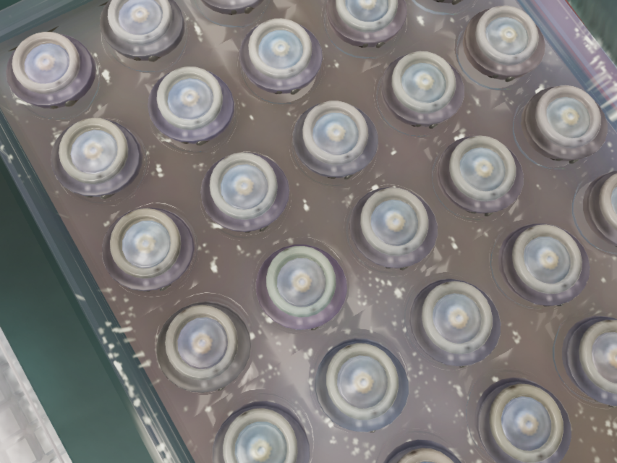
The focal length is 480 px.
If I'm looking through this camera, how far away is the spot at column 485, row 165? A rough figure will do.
approx. 0.22 m
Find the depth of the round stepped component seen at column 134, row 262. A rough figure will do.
approx. 0.20 m
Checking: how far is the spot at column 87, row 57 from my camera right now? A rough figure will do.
approx. 0.22 m
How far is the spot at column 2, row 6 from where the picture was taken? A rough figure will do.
approx. 0.25 m
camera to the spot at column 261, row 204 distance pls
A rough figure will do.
approx. 0.21 m
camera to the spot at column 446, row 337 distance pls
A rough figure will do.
approx. 0.21 m
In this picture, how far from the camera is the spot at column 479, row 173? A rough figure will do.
approx. 0.22 m
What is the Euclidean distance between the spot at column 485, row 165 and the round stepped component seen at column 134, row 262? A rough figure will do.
approx. 0.16 m
